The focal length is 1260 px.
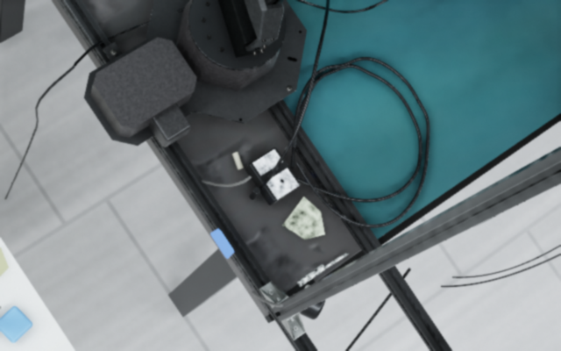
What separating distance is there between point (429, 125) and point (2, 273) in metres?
0.60

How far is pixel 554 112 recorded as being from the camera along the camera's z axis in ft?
5.78

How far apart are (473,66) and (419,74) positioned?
8.2cm

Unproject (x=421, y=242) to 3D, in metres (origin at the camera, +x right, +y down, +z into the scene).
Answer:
(0.121, 0.058, 1.084)

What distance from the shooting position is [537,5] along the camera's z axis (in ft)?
5.89

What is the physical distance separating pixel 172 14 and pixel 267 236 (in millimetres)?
312

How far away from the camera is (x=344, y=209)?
5.385 feet

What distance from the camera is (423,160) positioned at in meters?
1.70

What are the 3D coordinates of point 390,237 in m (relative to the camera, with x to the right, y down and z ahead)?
(0.146, 0.082, 1.673)

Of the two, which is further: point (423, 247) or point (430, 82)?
point (430, 82)

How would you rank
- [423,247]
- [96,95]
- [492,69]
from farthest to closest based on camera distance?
[492,69], [96,95], [423,247]

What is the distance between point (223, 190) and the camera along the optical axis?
1.63 meters

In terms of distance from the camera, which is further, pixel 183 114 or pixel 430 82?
pixel 430 82

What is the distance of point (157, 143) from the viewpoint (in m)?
1.62

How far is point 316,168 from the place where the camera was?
1645 millimetres

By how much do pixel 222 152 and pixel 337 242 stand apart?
0.19 meters

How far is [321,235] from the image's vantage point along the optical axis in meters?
1.65

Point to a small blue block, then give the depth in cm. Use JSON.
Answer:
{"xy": [10, 326], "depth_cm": 153.3}
